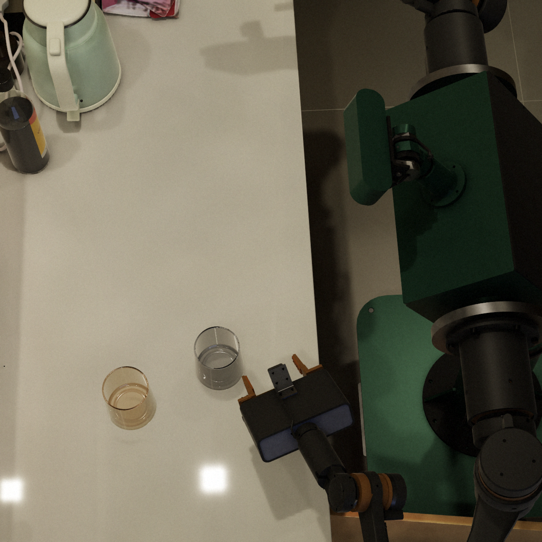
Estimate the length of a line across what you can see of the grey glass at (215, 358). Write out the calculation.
True span ≈ 7.5 cm
Edges: (194, 359), (242, 357)
Apparent span = sqrt((242 - 194)^2 + (359 - 357)^2) = 48 px
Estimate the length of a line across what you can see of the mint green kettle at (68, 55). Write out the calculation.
True span ≈ 15.0 cm
Edges: (28, 65), (114, 45)
Apparent span = sqrt((114 - 28)^2 + (65 - 45)^2) = 88 px
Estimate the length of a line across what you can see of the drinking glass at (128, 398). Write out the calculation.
True span ≈ 7.4 cm
Edges: (105, 406), (152, 390)
Apparent span = sqrt((152 - 105)^2 + (406 - 390)^2) = 50 px
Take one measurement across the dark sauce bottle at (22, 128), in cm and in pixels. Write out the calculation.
True span ≈ 6.5 cm
Edges: (2, 136), (40, 123)
Apparent span = sqrt((40 - 2)^2 + (136 - 123)^2) = 40 px
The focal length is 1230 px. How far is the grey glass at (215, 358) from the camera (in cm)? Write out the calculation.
Distance from the camera = focal length * true span / apparent span = 1230 * 7.5 / 48 = 192.2 cm
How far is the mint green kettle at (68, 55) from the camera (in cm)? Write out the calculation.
Distance from the camera = focal length * true span / apparent span = 1230 * 15.0 / 88 = 209.7 cm
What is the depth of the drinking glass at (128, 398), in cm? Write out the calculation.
Distance from the camera = focal length * true span / apparent span = 1230 * 7.4 / 50 = 182.0 cm
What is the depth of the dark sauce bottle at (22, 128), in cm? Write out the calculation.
Distance from the camera = focal length * true span / apparent span = 1230 * 6.5 / 40 = 199.9 cm
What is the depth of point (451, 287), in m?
1.662
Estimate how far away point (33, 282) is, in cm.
201.6
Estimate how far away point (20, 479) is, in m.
1.875
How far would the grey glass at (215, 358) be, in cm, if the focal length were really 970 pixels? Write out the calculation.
Distance from the camera = focal length * true span / apparent span = 970 * 7.5 / 48 = 151.6 cm
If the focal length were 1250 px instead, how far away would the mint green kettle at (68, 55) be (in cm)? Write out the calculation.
Distance from the camera = focal length * true span / apparent span = 1250 * 15.0 / 88 = 213.1 cm
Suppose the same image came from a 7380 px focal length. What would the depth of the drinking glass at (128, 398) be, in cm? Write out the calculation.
Distance from the camera = focal length * true span / apparent span = 7380 * 7.4 / 50 = 1092.2 cm
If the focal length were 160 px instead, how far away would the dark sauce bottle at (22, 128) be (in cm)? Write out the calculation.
Distance from the camera = focal length * true span / apparent span = 160 * 6.5 / 40 = 26.0 cm
